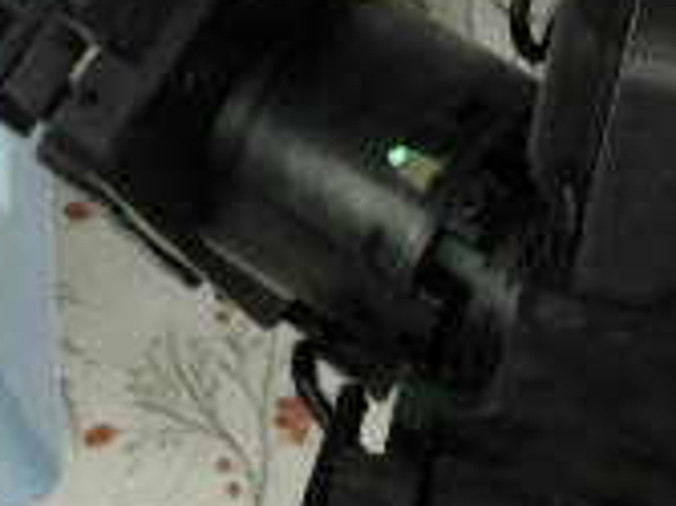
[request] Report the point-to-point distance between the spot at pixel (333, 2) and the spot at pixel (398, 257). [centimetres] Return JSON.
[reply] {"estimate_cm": 5.1}
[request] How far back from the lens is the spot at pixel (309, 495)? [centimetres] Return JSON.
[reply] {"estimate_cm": 47.0}
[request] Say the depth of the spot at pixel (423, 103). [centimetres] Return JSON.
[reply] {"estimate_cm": 50.5}
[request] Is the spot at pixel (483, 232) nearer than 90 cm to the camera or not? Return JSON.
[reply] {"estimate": true}
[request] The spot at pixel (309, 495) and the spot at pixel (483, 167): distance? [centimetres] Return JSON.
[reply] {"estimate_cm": 6.9}
